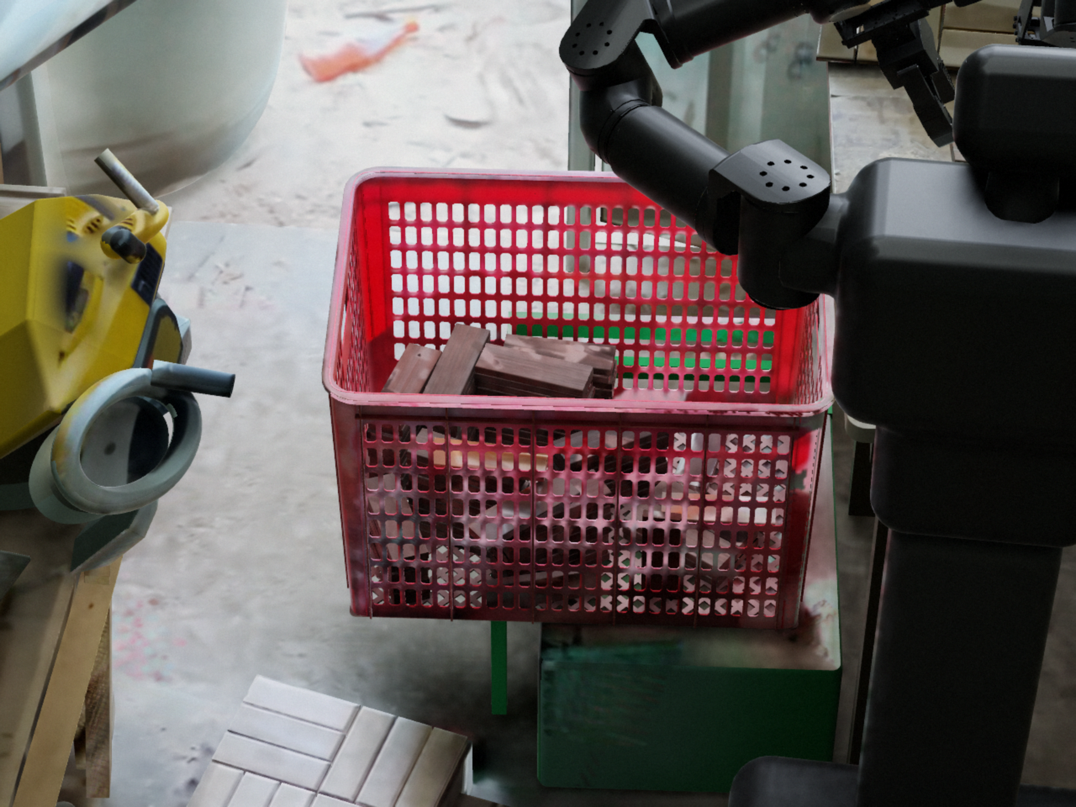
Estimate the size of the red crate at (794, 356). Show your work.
Actual size ≈ 59.0 cm
Opposite edges: (325, 390), (831, 405)
Apparent size = √((831 - 325)² + (405 - 390)²) = 506 px
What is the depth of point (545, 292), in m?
3.98
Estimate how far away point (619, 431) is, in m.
3.58
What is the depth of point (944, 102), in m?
3.44
